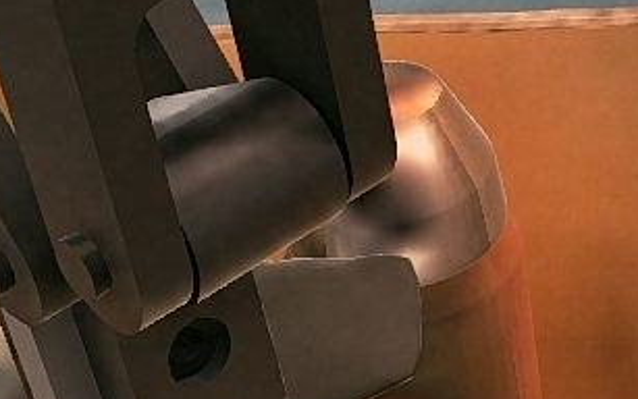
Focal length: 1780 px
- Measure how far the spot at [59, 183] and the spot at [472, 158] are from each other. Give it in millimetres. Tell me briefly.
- Approximately 99 millimetres.
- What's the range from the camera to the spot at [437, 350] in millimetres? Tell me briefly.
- Depth: 221 millimetres.
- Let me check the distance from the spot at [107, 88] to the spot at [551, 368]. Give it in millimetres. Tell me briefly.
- Straight line: 163 millimetres.
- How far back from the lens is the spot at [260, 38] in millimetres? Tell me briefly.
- It's 133 millimetres away.
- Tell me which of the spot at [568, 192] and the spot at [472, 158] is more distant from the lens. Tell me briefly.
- the spot at [568, 192]
